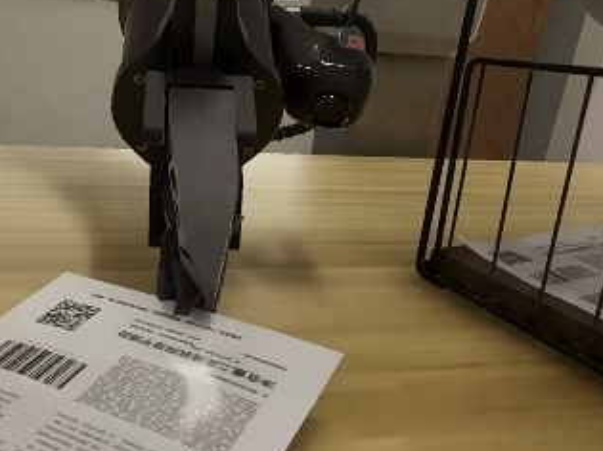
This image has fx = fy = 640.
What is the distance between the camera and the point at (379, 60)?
647 mm from the camera.

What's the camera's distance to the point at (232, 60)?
That's 242 mm.

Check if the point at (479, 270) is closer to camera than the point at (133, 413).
No

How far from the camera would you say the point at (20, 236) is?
Approximately 331 mm.

